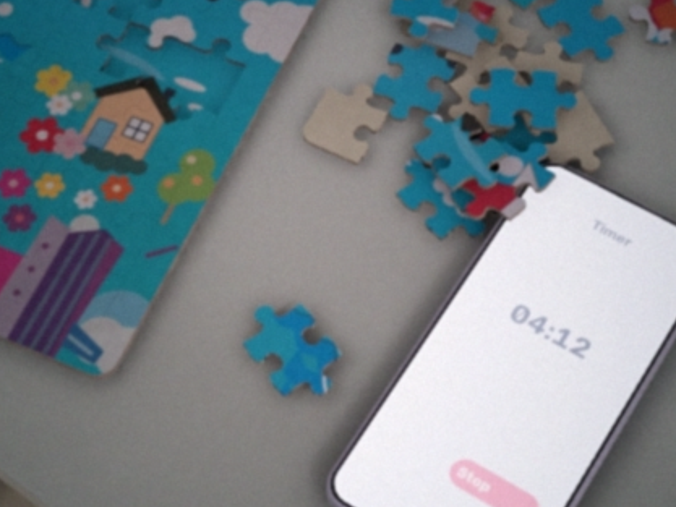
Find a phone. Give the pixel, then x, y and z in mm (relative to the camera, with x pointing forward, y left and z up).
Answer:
[543,409], at (614, -76, -57)

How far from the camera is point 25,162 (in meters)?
0.67

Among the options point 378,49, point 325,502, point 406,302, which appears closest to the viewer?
point 325,502

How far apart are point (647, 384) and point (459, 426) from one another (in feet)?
0.24

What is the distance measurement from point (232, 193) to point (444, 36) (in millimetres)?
114

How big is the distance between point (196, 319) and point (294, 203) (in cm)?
6.4

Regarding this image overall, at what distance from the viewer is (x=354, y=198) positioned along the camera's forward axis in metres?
0.67

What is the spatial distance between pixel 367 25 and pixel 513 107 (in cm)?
7.6

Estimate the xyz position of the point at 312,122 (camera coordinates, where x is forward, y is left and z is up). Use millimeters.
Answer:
(682, 11, 54)

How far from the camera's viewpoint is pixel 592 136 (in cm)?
67.6

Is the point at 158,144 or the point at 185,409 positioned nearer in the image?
the point at 185,409

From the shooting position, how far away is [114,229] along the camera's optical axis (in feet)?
2.15

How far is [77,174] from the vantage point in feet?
2.19

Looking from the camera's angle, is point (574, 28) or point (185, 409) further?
point (574, 28)

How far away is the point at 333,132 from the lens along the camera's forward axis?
26.77 inches

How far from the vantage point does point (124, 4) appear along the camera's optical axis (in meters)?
0.71

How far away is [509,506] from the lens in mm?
596

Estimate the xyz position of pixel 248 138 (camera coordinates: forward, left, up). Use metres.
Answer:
(0.682, 0.036, 0.047)
